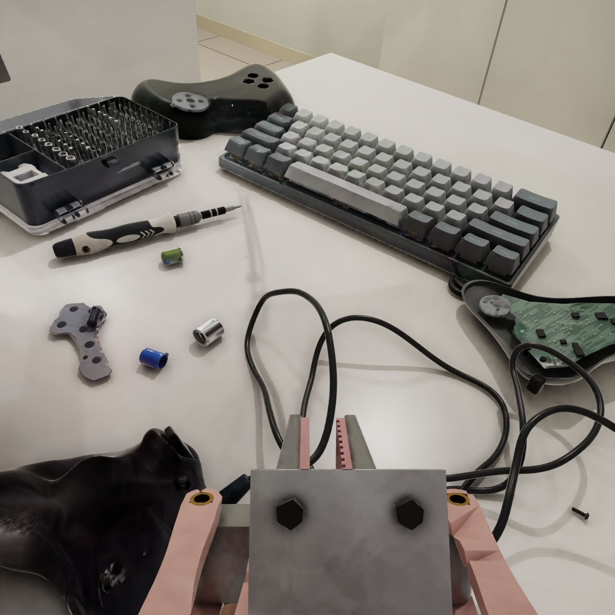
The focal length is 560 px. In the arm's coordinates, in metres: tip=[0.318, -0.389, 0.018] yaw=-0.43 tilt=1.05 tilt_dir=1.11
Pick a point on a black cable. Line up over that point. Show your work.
Black cable: pixel (519, 468)
Spot straight below the gripper: (306, 559)
Error right in the image: about 0.093 m
Error up in the image: about 0.021 m
Image right, in the arm's axes = (cos(yaw), sin(yaw)) = (cos(-0.43), sin(-0.43)) = (0.909, -0.417)
Image up, in the arm's axes = (-sin(yaw), cos(yaw)) = (0.417, 0.909)
Move = error right * image right + error up * image up = 0.093 * (0.909, -0.417) + 0.021 * (0.417, 0.909) = (0.093, -0.020) m
Goal = tip + move = (0.318, -0.389) + (0.093, -0.020) = (0.411, -0.409) m
Distance to move = sqrt(0.093^2 + (-0.020)^2) = 0.095 m
Lined up already (within 0.02 m)? 0.095 >= 0.02, so no
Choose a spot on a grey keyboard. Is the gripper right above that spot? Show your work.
Grey keyboard: pixel (362, 185)
Spot straight below the gripper: (306, 559)
Error right in the image: about 0.046 m
Error up in the image: about 0.317 m
Image right, in the arm's axes = (cos(yaw), sin(yaw)) = (cos(-0.43), sin(-0.43)) = (0.909, -0.417)
Image up, in the arm's axes = (-sin(yaw), cos(yaw)) = (0.417, 0.909)
Move = error right * image right + error up * image up = 0.046 * (0.909, -0.417) + 0.317 * (0.417, 0.909) = (0.174, 0.269) m
Goal = tip + move = (0.318, -0.389) + (0.174, 0.269) = (0.492, -0.120) m
Distance to move = sqrt(0.174^2 + 0.269^2) = 0.320 m
Lined up (within 0.02 m)? 0.320 >= 0.02, so no
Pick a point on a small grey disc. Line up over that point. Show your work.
Small grey disc: pixel (498, 310)
Spot straight below the gripper: (306, 559)
Error right in the image: about 0.130 m
Error up in the image: about 0.165 m
Image right, in the arm's axes = (cos(yaw), sin(yaw)) = (cos(-0.43), sin(-0.43)) = (0.909, -0.417)
Image up, in the arm's axes = (-sin(yaw), cos(yaw)) = (0.417, 0.909)
Move = error right * image right + error up * image up = 0.130 * (0.909, -0.417) + 0.165 * (0.417, 0.909) = (0.187, 0.096) m
Goal = tip + move = (0.318, -0.389) + (0.187, 0.096) = (0.505, -0.293) m
Distance to move = sqrt(0.187^2 + 0.096^2) = 0.210 m
Lined up already (within 0.02 m)? 0.210 >= 0.02, so no
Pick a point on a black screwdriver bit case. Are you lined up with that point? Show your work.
Black screwdriver bit case: pixel (131, 139)
Spot straight below the gripper: (306, 559)
Error right in the image: about -0.159 m
Error up in the image: about 0.349 m
Image right, in the arm's axes = (cos(yaw), sin(yaw)) = (cos(-0.43), sin(-0.43)) = (0.909, -0.417)
Image up, in the arm's axes = (-sin(yaw), cos(yaw)) = (0.417, 0.909)
Move = error right * image right + error up * image up = -0.159 * (0.909, -0.417) + 0.349 * (0.417, 0.909) = (0.001, 0.384) m
Goal = tip + move = (0.318, -0.389) + (0.001, 0.384) = (0.319, -0.005) m
Distance to move = sqrt(0.001^2 + 0.384^2) = 0.384 m
Lined up (within 0.02 m)? 0.384 >= 0.02, so no
